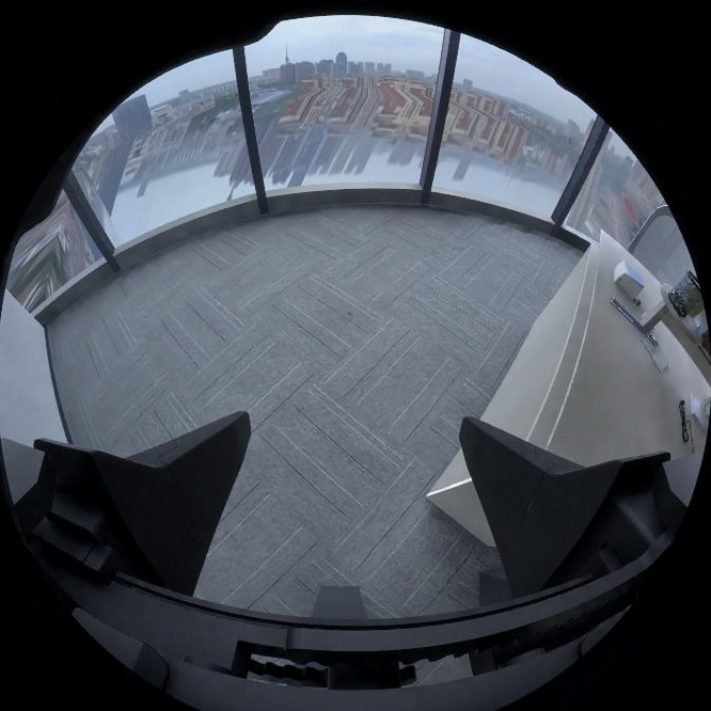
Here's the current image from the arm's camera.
[request] Looking at the gripper, is point (563, 439) off to its left or its right?
[reply] right
[request] How far should the end effector advance along its axis to be level with point (563, 439) (cm)? Roughly is fine.
[reply] 23
[request] Q: Based on the wrist camera image, which vertical direction must the end effector shift to point directly at point (563, 439)?
[reply] down
